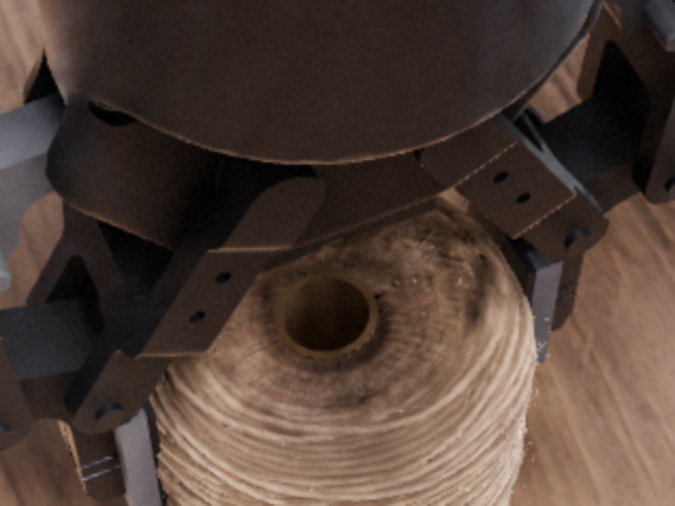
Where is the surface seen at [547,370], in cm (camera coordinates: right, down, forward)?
(4.8, 2.7, 42.9)

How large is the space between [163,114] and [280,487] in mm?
97

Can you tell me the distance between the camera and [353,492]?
302 mm

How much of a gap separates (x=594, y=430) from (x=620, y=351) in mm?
22

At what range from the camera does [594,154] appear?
12.31 inches

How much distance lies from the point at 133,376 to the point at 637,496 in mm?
159

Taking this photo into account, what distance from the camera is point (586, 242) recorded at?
0.313m

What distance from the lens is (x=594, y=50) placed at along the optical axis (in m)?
0.312

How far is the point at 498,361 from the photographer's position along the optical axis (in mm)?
311

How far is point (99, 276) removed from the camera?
28.5 cm

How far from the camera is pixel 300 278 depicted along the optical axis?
322mm

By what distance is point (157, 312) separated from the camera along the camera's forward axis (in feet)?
0.890

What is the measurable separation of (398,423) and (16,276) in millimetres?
167

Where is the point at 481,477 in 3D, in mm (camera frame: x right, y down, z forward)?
(24, 38, 318)

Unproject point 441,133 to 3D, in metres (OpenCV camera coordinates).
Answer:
(0.012, -0.014, 0.225)

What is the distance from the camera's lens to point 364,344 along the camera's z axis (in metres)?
0.314
